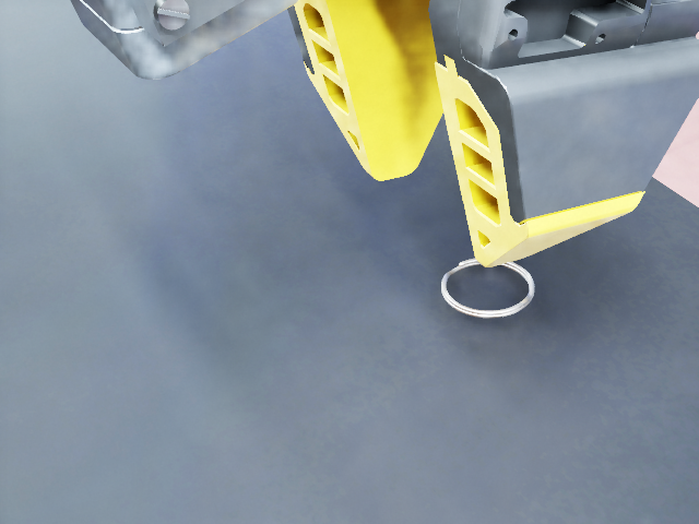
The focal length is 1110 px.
Prompt: The silver split ring at x=461, y=265 — depth? In centimeters, please. Roughly is fine. Number only.
Response: 35

Prompt: How far is the silver split ring at x=461, y=265 away from the point at x=221, y=180? In centimeters, please. Roughly is fine. Number only.
Response: 10

Prompt: the point at x=509, y=114 vs the point at x=19, y=282, which is further away
Response: point at x=19, y=282

Prompt: From the camera, how far is the point at x=221, y=180? In centimeters, please. Roughly is fine. Number only.
Response: 39

Prompt: How far back from the lens is the point at x=298, y=345? In centimeters, please. Roughly is fine. Number only.
Response: 33

Prompt: Checking: how far is the point at x=554, y=132 from my camera right now? In centimeters, please. Roughly is fine. Number only.
Response: 23

Prompt: Determine the distance from the point at x=99, y=233 to the point at x=19, y=397. In centimeters, please. Roughly is fine. Number only.
Response: 7

Prompt: Distance of the point at x=19, y=282 relative to the point at x=554, y=132? In centimeters, please. Roughly is fine. Number only.
Response: 19

